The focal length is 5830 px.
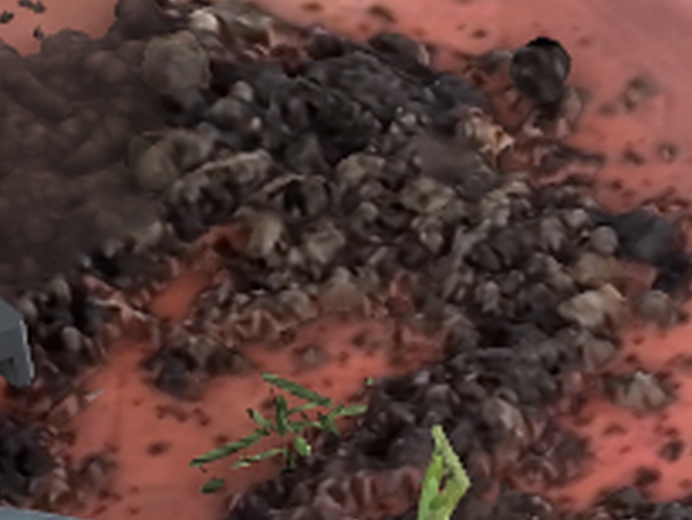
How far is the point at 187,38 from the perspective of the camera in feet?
5.193

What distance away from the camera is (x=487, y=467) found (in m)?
1.496

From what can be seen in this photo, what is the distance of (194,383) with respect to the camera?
151.4 centimetres

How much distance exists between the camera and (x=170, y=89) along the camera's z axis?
1.579 m

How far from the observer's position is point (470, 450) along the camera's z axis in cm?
149.5

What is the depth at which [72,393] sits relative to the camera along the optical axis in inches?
59.22

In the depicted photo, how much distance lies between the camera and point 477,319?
1.528 metres

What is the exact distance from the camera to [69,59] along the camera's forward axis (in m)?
1.591

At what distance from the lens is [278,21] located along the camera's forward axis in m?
1.611

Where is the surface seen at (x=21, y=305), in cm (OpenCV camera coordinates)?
(-8.5, 1.2, 152.1)
